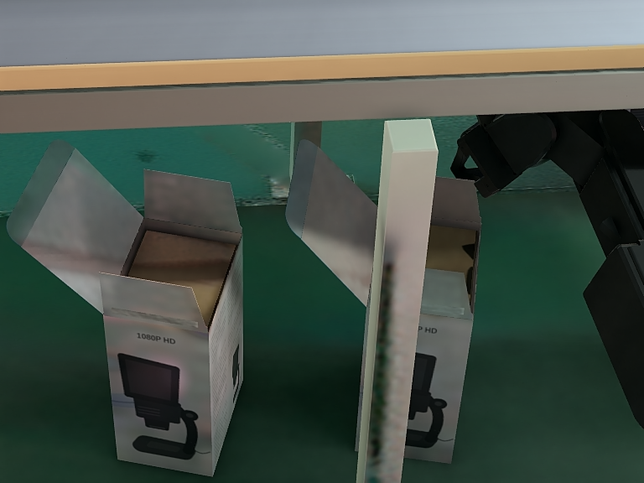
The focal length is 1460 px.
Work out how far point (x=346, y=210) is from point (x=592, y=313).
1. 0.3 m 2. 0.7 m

1.

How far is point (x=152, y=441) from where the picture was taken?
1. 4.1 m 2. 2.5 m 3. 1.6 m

3.

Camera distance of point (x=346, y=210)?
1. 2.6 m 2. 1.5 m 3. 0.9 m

2.

